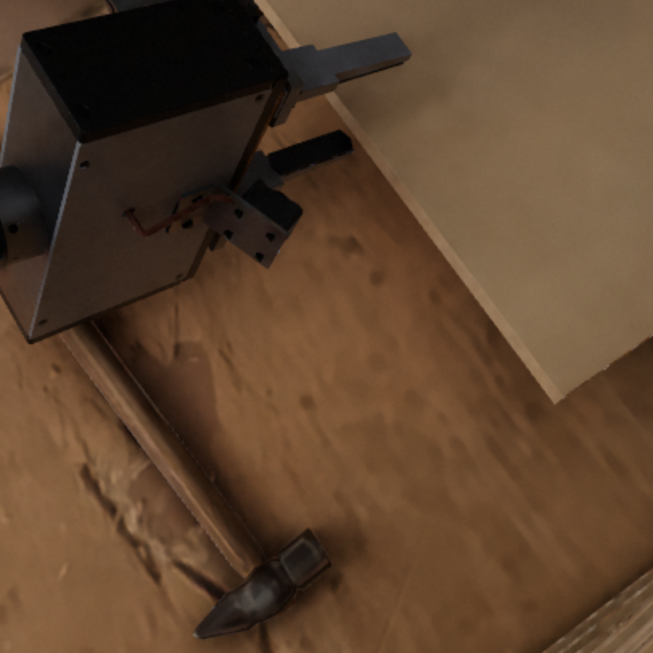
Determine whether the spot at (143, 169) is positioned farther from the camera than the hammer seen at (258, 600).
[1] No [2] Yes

[1] No

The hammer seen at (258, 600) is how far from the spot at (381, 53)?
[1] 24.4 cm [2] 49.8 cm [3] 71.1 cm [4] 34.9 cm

[1] 24.4 cm

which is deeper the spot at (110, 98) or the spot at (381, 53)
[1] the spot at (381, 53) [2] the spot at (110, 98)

[1] the spot at (381, 53)

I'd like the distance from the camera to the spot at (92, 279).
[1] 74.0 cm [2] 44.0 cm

[2] 44.0 cm

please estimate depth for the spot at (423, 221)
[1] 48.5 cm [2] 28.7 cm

[1] 48.5 cm

